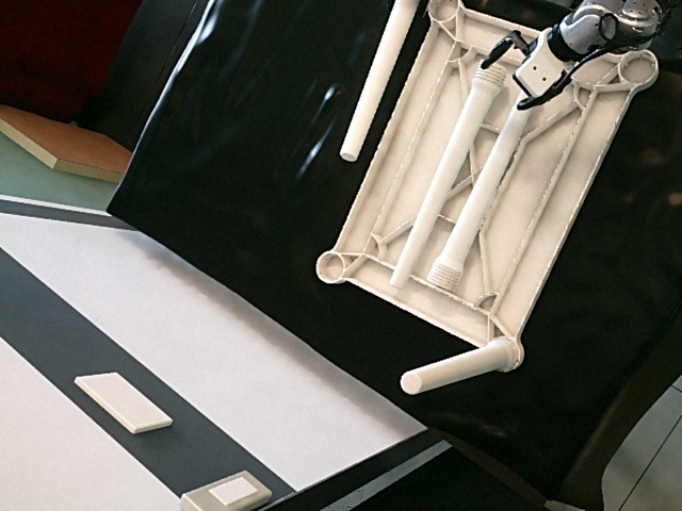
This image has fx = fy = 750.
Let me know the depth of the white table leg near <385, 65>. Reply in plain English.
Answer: From the viewpoint of this photo, the white table leg near <385, 65> is 1.23 metres away.
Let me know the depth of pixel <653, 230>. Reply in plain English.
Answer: From the viewpoint of this photo, pixel <653, 230> is 1.20 metres away.
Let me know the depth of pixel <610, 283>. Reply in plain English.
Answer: From the viewpoint of this photo, pixel <610, 283> is 1.23 metres away.
